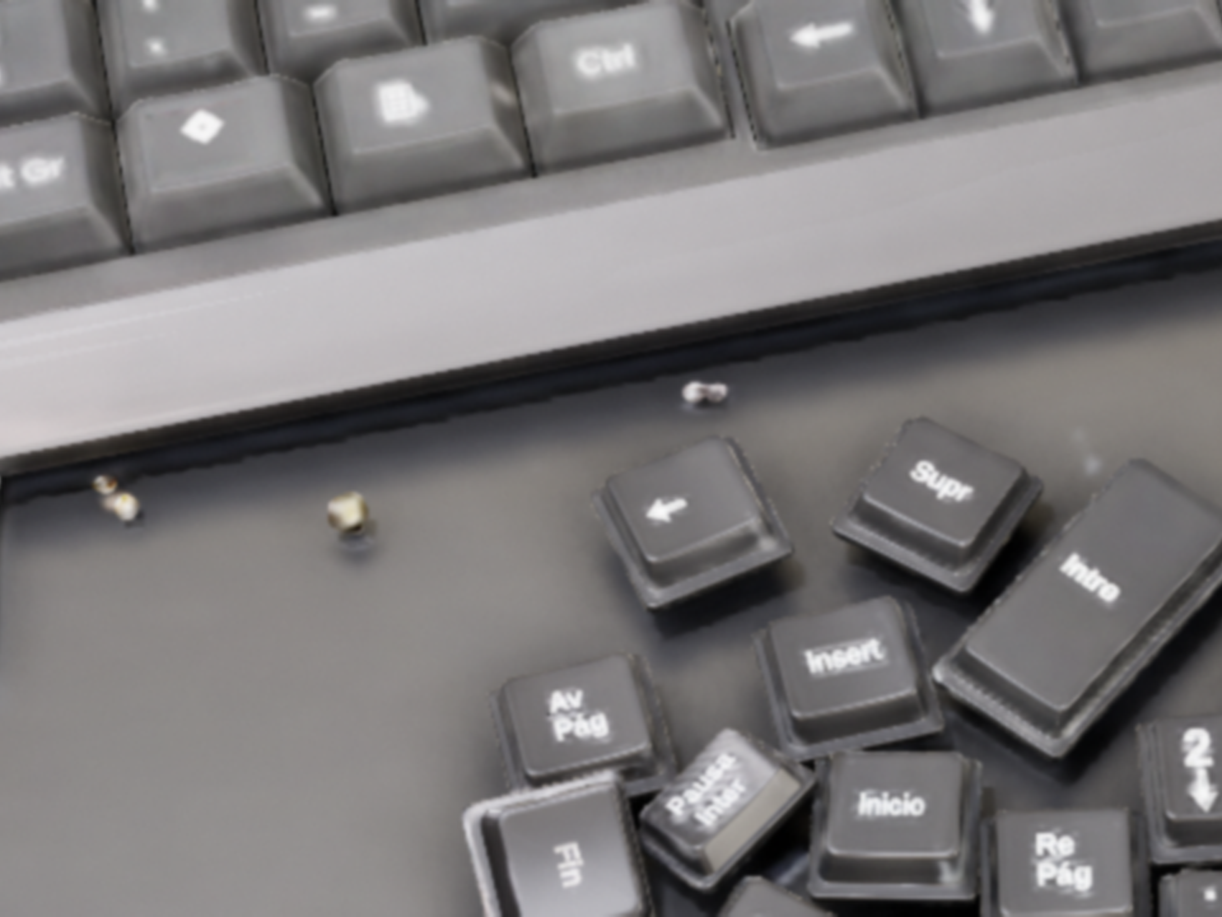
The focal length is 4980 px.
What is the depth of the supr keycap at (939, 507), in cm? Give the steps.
Physical span ≈ 1.7 cm
Edges: (876, 462), (1000, 551)
Span in the image = √((1000 - 876)² + (551 - 462)²) = 153 px
Depth = focal length × physical span / span in the image = 4980 × 1.7 / 153 = 55.3 cm
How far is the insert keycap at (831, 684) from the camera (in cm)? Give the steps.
Physical span ≈ 1.8 cm
Edges: (766, 701), (926, 661)
Span in the image = √((926 - 766)² + (701 - 661)²) = 165 px
Depth = focal length × physical span / span in the image = 4980 × 1.8 / 165 = 54.3 cm
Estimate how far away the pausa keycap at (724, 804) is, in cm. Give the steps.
Physical span ≈ 1.8 cm
Edges: (662, 868), (778, 751)
Span in the image = √((778 - 662)² + (868 - 751)²) = 165 px
Depth = focal length × physical span / span in the image = 4980 × 1.8 / 165 = 54.3 cm
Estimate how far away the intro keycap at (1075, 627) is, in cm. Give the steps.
Physical span ≈ 3.5 cm
Edges: (990, 721), (1197, 494)
Span in the image = √((1197 - 990)² + (721 - 494)²) = 307 px
Depth = focal length × physical span / span in the image = 4980 × 3.5 / 307 = 56.8 cm
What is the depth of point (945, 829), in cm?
52.8
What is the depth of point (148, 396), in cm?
56.5
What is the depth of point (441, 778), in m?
0.547
